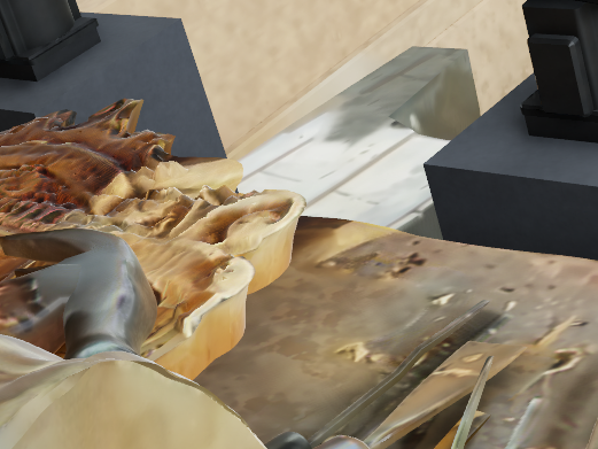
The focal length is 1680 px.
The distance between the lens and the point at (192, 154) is 1.183 m.
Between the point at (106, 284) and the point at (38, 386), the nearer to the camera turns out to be the point at (38, 386).
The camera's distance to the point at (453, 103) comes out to 2.319 m.
